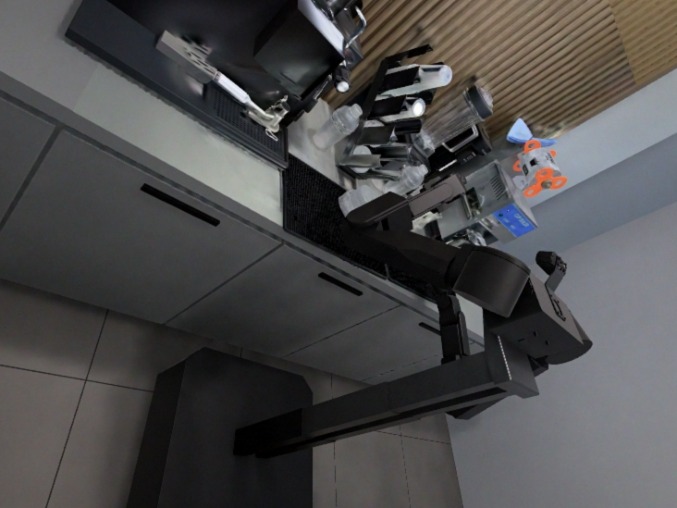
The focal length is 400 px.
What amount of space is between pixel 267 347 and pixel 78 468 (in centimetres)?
75.7

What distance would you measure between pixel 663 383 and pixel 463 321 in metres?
1.667

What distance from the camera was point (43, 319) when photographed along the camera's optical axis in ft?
4.468

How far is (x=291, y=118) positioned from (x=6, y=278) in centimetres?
98.6

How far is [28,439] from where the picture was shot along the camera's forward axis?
1203 mm

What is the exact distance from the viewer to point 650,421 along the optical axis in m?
2.148

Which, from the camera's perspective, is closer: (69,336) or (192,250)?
(192,250)

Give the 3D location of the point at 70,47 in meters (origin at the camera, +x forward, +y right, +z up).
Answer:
(0.814, -0.541, 0.417)

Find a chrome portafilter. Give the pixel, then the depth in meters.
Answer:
(264, 117), 1.134 meters

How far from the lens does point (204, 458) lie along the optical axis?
130.1 centimetres

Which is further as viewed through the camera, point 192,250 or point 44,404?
point 44,404

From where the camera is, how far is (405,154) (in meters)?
1.357

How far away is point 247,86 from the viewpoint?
43.57 inches

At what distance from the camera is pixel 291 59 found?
0.950 meters

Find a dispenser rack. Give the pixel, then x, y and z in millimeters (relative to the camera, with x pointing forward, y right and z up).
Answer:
(392, 128), at (1294, 176, 409)

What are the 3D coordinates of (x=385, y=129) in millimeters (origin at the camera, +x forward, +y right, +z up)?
(1320, 155, 414)

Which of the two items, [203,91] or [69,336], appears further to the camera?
[69,336]

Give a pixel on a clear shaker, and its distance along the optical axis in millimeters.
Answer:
(334, 125), 1325 millimeters

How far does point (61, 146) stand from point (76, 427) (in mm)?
947

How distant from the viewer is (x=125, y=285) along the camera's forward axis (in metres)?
1.290
